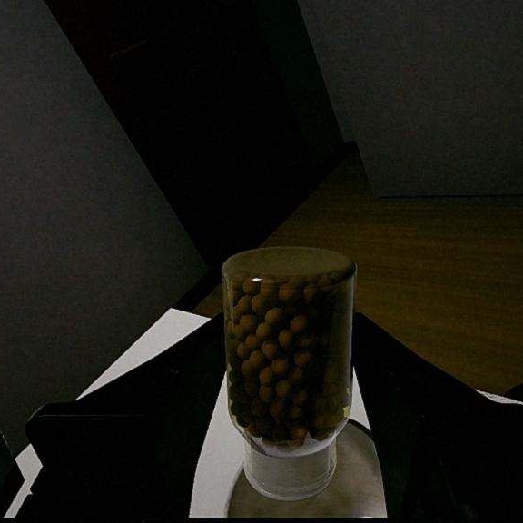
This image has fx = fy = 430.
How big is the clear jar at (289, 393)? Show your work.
True size ≈ 9.3 cm
Edges: (289, 246), (289, 502)
Size in pixels = 502 − 246 = 256 px
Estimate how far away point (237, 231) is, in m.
2.021
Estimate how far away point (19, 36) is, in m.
1.325
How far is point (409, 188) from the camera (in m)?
1.877
